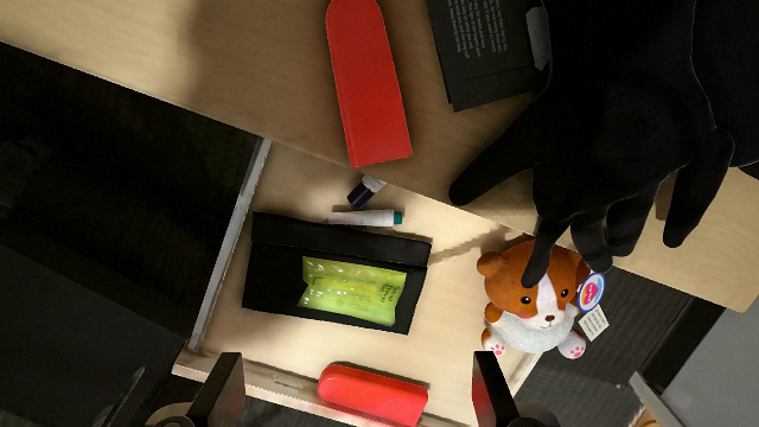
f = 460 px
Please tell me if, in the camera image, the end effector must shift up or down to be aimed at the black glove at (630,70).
Up
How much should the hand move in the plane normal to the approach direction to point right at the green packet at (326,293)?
Left: 0.043 m, down: 0.089 m
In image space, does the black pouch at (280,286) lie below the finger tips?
No
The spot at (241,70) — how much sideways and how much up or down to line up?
Left: 0.082 m, up: 0.114 m
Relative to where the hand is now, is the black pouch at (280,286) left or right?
Left
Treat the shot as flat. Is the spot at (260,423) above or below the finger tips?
Below
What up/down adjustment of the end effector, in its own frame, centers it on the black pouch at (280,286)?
Down: 0.081 m
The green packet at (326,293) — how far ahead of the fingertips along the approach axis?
0.245 m
